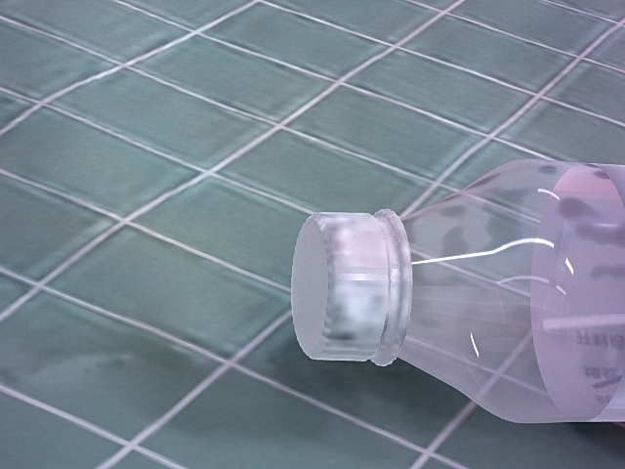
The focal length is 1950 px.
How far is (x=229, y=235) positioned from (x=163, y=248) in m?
0.019

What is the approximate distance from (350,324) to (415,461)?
0.034m

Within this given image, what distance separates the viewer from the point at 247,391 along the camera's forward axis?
16.37 inches

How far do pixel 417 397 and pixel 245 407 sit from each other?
40mm

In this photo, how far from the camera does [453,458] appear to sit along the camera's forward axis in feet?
1.330

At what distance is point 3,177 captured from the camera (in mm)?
485

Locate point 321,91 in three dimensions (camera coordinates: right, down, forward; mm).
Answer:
(3, -41, 564)

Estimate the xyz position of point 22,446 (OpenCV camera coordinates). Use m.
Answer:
(-0.057, 0.042, 0.385)

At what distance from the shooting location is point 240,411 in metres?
0.408

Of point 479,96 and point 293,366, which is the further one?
point 479,96

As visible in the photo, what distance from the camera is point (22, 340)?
1.377ft

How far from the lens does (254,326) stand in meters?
0.440

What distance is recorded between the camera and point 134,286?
17.62 inches

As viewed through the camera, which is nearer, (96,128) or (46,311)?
(46,311)

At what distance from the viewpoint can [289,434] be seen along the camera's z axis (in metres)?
0.404

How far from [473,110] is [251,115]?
7.0cm

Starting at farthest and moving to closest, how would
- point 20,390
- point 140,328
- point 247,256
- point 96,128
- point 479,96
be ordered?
point 479,96 → point 96,128 → point 247,256 → point 140,328 → point 20,390

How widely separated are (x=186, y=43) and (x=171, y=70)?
0.022 m

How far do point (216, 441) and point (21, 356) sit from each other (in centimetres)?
4.8

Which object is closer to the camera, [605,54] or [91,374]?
[91,374]

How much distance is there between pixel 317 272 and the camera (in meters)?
0.395

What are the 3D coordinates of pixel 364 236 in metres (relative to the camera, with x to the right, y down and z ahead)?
(0.011, 0.000, 0.393)

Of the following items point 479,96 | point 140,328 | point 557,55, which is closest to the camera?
point 140,328
